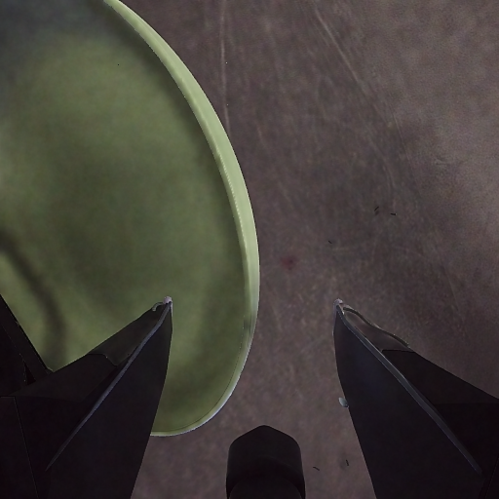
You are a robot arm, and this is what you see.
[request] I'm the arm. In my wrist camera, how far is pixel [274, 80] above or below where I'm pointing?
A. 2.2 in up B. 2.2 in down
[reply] A.
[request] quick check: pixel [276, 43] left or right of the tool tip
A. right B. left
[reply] A.
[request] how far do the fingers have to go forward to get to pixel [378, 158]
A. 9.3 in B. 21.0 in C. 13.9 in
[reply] A.
